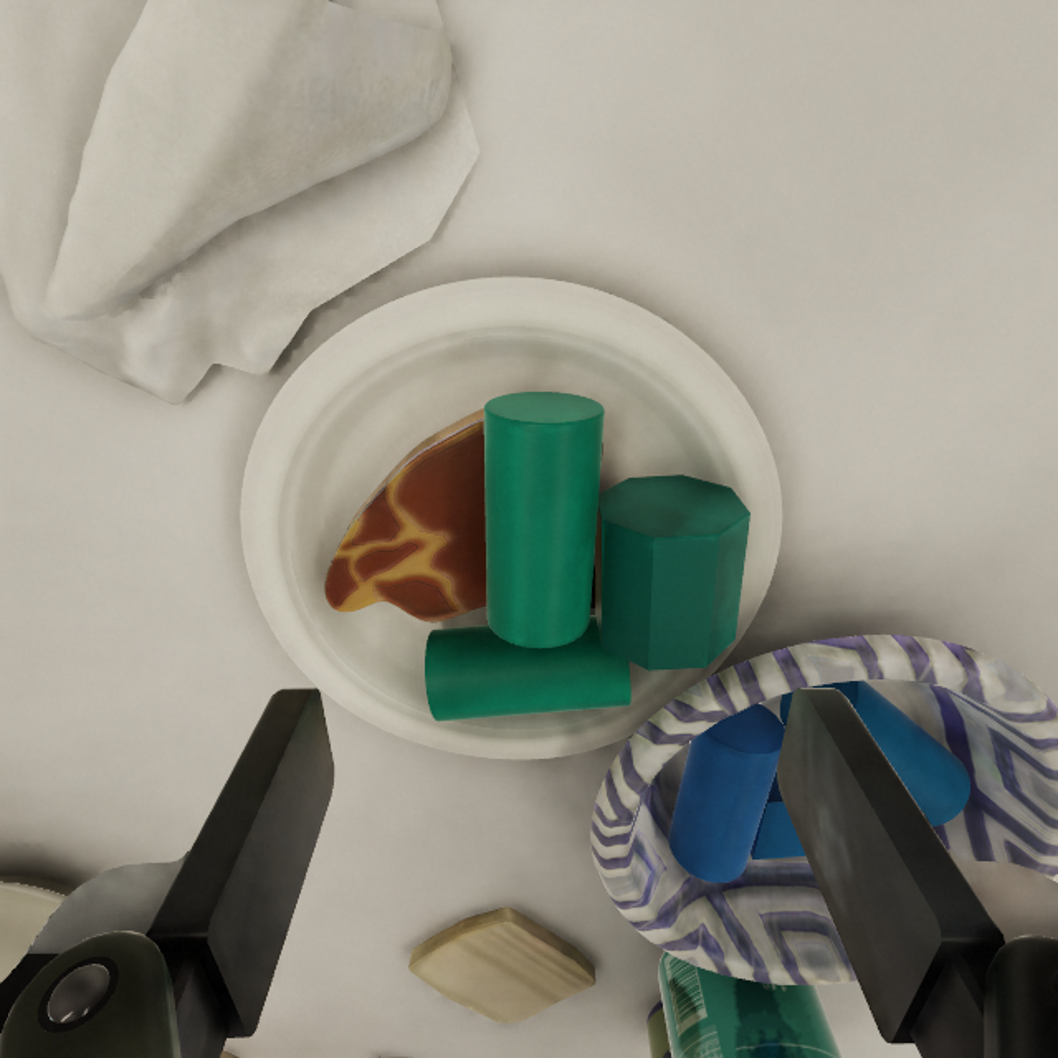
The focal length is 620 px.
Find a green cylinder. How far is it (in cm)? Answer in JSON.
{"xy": [546, 500], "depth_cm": 14.0}
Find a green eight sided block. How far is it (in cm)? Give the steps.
Location: (655, 615)
Opposite edges: (672, 476), (672, 669)
Apparent size = 669 - 476 = 193 px
True size ≈ 5.3 cm
Distance from the camera = focal length * true size / apparent size = 620 * 5.3 / 193 = 17.0 cm
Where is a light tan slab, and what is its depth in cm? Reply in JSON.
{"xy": [516, 951], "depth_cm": 27.7}
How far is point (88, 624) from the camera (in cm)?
20.7
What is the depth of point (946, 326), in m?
0.164
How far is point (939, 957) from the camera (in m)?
0.063
